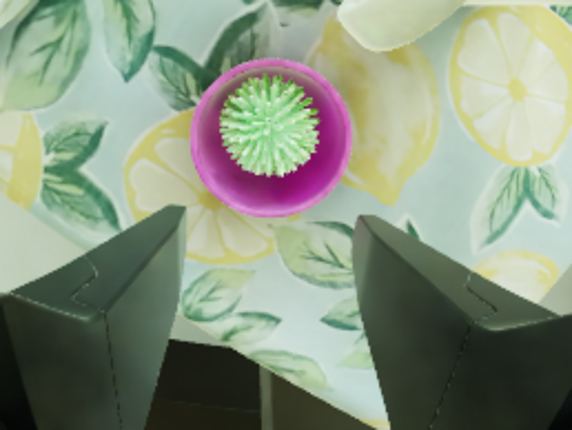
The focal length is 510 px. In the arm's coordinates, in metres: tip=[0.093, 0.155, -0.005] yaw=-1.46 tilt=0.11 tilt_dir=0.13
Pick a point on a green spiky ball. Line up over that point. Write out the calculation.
Green spiky ball: pixel (264, 140)
Going straight down, the gripper lands at: (261, 148)
Offset right in the image ≈ 0.001 m
Offset up in the image ≈ 0.004 m
Image right, in the arm's axes = (cos(yaw), sin(yaw)) = (cos(-1.46), sin(-1.46)) = (0.111, -0.994)
Image up, in the arm's axes = (-sin(yaw), cos(yaw)) = (0.994, 0.111)
Move = offset right * image right + offset up * image up = 0.001 * (0.111, -0.994) + 0.004 * (0.994, 0.111) = (0.004, -0.001) m
Target = tip + move = (0.093, 0.155) + (0.004, -0.001) = (0.097, 0.154) m
Distance to move = sqrt(0.004^2 + (-0.001)^2) = 0.004 m
Lined up before moving (within 0.02 m)? 0.004 < 0.02, so yes
